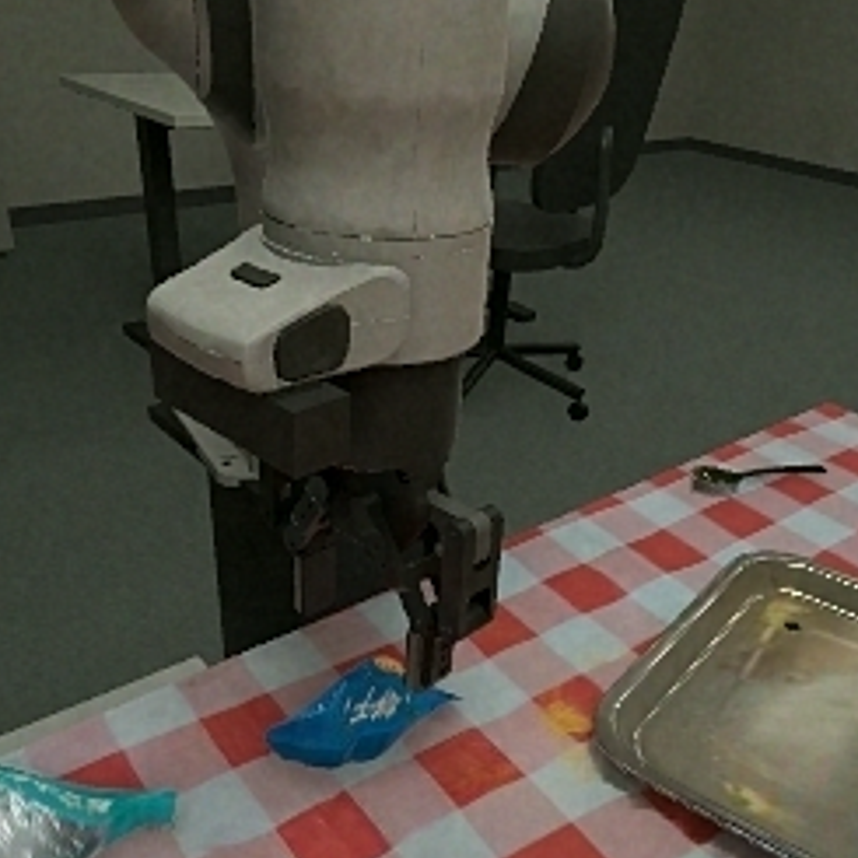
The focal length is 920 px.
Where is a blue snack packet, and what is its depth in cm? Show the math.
Pixel: (337, 730)
Opposite edges: (336, 682), (386, 752)
Size in pixels = √((386 − 336)² + (752 − 682)²) = 86 px
Real size ≈ 4.5 cm
Depth = focal length × real size ÷ size in pixels = 920 × 4.5 ÷ 86 = 48.1 cm
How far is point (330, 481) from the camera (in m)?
0.408
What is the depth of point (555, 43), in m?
0.377
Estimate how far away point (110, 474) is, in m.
2.193
